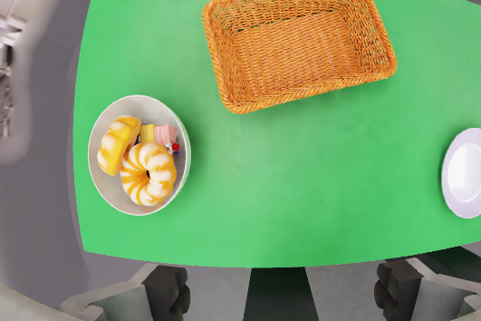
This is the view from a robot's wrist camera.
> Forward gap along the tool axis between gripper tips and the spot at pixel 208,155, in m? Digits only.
0.396
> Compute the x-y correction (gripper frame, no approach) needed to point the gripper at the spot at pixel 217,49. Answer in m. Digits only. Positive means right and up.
[-0.093, 0.203]
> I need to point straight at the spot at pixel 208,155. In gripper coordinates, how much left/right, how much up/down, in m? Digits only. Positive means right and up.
[-0.122, 0.023]
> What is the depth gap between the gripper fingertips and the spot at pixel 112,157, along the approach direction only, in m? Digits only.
0.277
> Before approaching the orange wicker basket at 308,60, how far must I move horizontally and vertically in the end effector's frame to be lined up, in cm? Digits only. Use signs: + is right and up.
[6.6, 20.3]
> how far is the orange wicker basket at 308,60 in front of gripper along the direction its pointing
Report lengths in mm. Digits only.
393
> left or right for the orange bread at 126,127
left
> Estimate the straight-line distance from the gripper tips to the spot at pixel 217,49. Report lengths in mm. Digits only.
396
